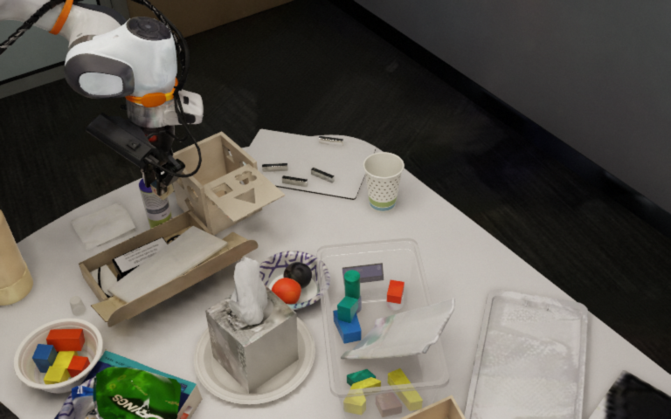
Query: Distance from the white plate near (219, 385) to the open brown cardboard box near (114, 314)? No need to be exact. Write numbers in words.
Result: Twenty-three centimetres.
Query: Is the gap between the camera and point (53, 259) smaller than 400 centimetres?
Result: Yes.
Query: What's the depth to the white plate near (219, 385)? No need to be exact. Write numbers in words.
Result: One hundred thirty-six centimetres.
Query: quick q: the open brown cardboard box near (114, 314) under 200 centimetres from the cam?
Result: Yes.
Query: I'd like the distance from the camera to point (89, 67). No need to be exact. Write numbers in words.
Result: One hundred twenty centimetres.
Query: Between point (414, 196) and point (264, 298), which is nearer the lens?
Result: Point (264, 298).
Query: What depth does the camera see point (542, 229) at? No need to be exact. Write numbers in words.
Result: Two hundred seventy-five centimetres.
